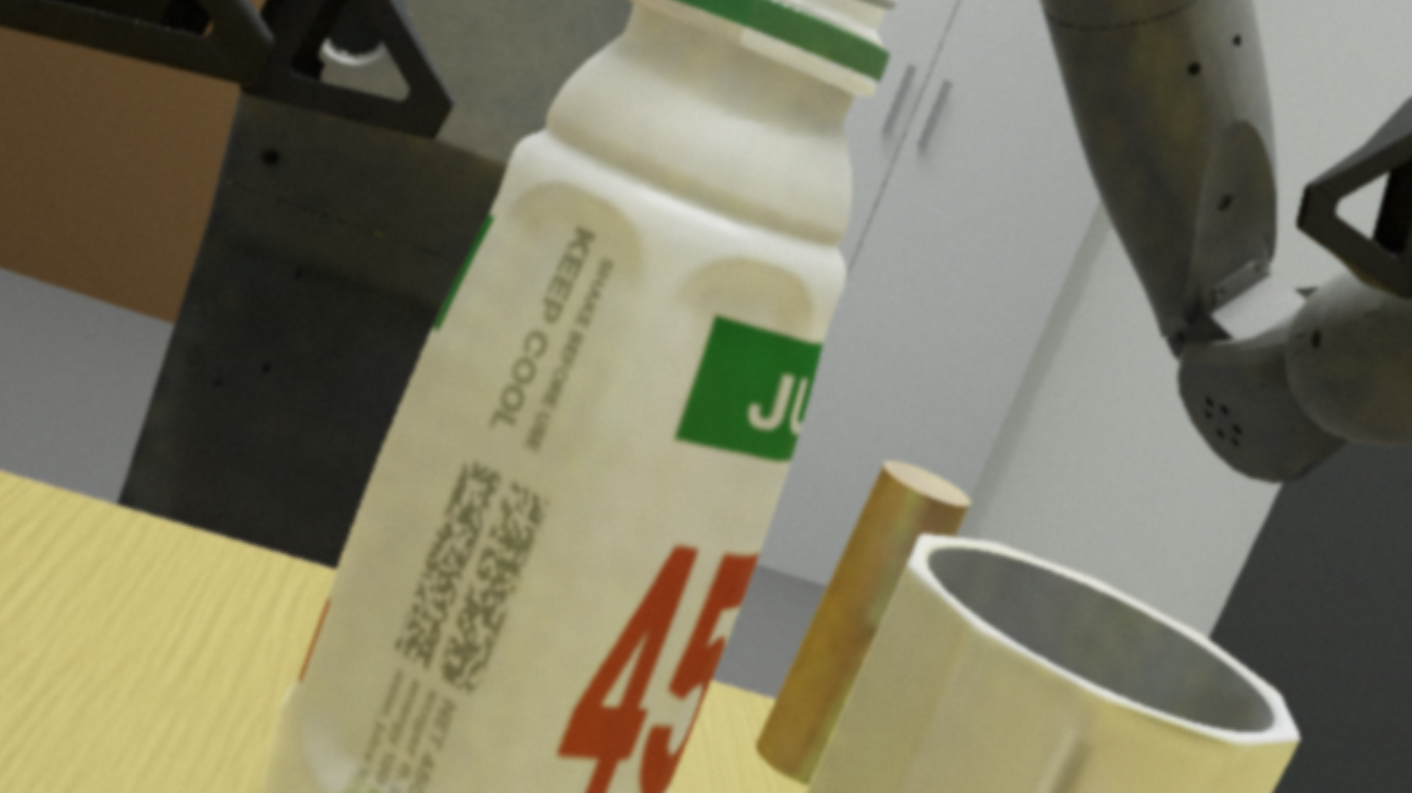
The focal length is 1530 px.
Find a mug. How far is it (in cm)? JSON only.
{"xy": [986, 769], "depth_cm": 27.1}
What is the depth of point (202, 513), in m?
0.698
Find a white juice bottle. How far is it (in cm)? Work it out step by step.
Pixel: (466, 597)
Edges: (393, 418), (756, 560)
Apparent span = sqrt((756 - 393)^2 + (560 - 418)^2) = 390 px
Actual span: about 5.6 cm
Distance from the camera = focal length * actual span / apparent span = 1530 * 5.6 / 390 = 22.0 cm
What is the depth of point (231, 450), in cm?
69.3
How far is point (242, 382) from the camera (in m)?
0.685
